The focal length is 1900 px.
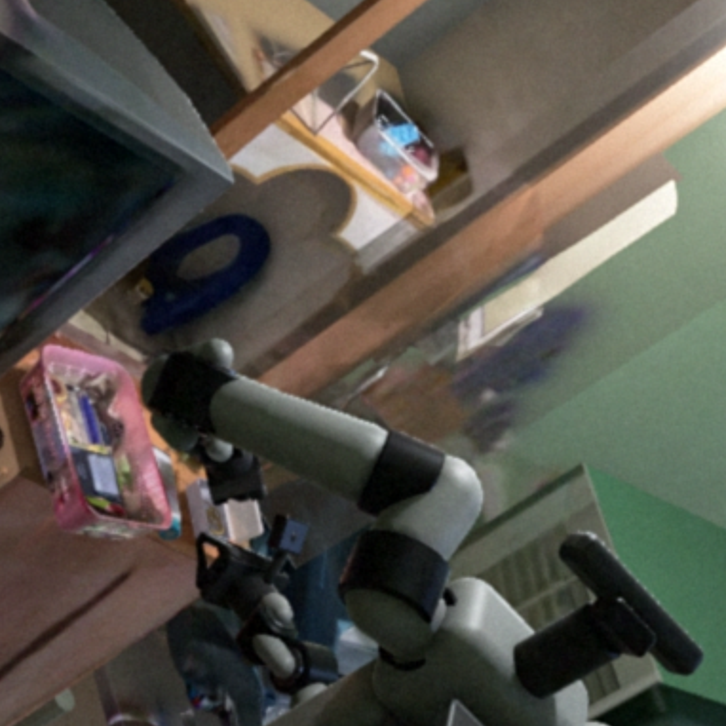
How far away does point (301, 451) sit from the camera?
184.3cm

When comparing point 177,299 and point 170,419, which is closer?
point 170,419

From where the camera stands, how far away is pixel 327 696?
1.911m

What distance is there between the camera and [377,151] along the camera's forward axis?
225.0cm

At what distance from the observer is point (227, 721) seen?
106.20 inches

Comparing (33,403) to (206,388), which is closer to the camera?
(206,388)

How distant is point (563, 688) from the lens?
5.963 ft

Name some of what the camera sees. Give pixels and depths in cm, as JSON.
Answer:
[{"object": "dark blue ring", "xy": [208, 289], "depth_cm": 254.1}, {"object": "pink plastic basket", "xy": [109, 420], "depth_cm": 233.2}]

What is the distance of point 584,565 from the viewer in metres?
1.755

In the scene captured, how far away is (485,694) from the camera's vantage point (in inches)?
71.17

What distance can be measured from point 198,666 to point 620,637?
1.045m

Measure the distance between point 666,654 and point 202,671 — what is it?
1.032 meters

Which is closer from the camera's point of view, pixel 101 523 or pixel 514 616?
pixel 514 616

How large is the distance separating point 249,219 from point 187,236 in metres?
0.100

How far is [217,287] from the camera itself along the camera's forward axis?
2.535 meters

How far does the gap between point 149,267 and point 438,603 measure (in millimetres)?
968

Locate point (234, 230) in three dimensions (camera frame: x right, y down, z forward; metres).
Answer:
(-0.175, -0.180, 2.581)

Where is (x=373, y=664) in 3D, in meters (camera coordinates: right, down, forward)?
(0.010, 0.300, 1.895)
